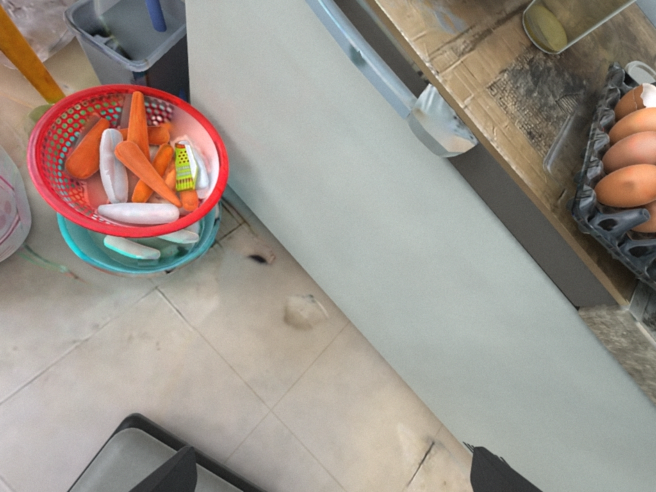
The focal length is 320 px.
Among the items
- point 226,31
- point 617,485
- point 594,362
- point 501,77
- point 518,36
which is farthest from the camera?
point 617,485

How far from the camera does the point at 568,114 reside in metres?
0.423

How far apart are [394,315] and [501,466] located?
729 millimetres

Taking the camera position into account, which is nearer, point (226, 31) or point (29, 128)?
point (226, 31)

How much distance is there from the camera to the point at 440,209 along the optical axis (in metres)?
0.477

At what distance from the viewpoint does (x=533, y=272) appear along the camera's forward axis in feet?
1.432

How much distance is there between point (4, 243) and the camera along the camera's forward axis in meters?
0.728

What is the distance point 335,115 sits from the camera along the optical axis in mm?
502

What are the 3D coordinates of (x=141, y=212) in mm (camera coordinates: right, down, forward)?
(-405, -73, 704)

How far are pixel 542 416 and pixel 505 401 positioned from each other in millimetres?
72

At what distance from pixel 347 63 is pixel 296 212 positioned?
0.429 metres

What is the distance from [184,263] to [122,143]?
300 millimetres

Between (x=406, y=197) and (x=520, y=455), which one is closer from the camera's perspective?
(x=406, y=197)

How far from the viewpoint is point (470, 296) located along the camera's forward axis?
557 millimetres

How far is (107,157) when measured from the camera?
0.694 meters

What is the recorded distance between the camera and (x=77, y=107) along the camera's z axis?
687 mm

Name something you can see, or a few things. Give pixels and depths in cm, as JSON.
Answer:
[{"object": "flat orange-yellow bar", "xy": [24, 55], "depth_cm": 73.5}, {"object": "carrot", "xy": [85, 154], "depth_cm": 67.7}, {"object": "radish", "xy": [140, 216], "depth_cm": 70.4}, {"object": "curved gray bar", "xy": [329, 9], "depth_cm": 33.7}, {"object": "green grater", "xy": [181, 152], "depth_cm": 78.0}]

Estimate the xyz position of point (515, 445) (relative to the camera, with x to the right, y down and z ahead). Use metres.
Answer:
(0.462, 0.492, 0.800)
